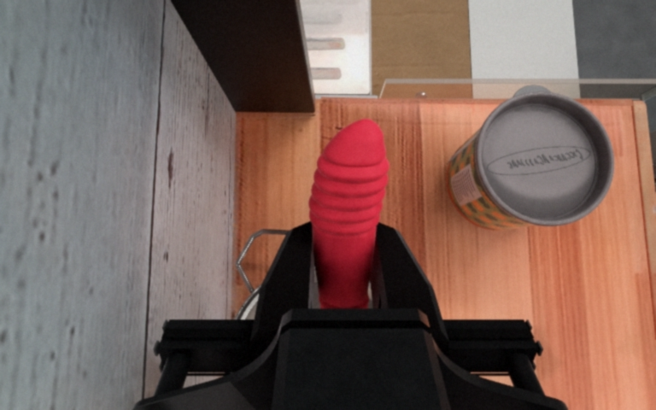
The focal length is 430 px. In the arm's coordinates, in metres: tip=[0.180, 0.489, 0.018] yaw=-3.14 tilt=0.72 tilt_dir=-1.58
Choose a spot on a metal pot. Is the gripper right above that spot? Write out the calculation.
Metal pot: pixel (245, 313)
Where the gripper would land: (334, 256)
Offset right in the image: about -0.046 m
Offset up in the image: about -0.030 m
Image right, in the arm's axes = (cos(yaw), sin(yaw)) = (cos(-3.14), sin(-3.14)) = (-1.000, -0.002)
Image up, in the arm's axes = (-sin(yaw), cos(yaw)) = (0.002, -1.000)
Move = offset right * image right + offset up * image up = -0.046 * (-1.000, -0.002) + (-0.030) * (0.002, -1.000) = (0.046, 0.030) m
New position = tip + move = (0.180, 0.489) + (0.046, 0.030) = (0.226, 0.519) m
Distance to move = sqrt(0.046^2 + 0.030^2) = 0.055 m
Lined up (within 0.02 m)? 0.055 >= 0.02, so no
